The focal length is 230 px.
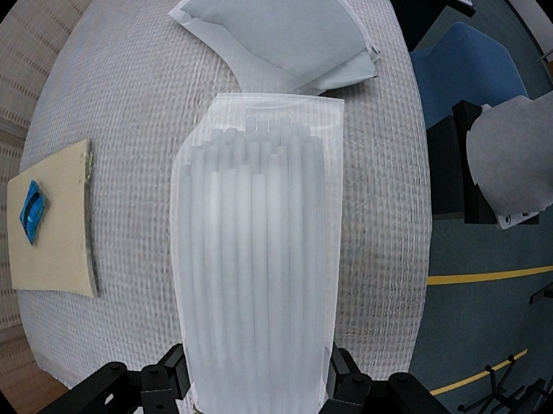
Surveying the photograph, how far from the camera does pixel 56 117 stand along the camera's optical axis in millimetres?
247

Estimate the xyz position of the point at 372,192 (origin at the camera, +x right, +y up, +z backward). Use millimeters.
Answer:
(105, 16, -234)

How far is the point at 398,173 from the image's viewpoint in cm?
23.5

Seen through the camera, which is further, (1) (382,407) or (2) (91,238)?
(2) (91,238)

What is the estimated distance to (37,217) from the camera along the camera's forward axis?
206mm

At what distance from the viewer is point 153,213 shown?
0.762ft

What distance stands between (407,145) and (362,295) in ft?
0.60

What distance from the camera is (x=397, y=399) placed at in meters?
0.06

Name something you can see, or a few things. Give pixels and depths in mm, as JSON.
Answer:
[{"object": "blue snack packet", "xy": [28, 223], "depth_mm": 201}]

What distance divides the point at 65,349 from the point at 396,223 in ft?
1.79

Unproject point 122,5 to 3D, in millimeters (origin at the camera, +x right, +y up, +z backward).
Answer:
(-328, 430, -269)

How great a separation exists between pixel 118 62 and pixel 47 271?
13.66 inches

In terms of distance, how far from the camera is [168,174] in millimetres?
235

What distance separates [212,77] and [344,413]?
0.32 meters

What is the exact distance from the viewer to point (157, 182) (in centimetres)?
23.5

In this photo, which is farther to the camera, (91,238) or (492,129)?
(91,238)

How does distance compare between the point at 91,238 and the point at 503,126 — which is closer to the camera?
the point at 503,126

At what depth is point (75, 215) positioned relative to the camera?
0.22 meters
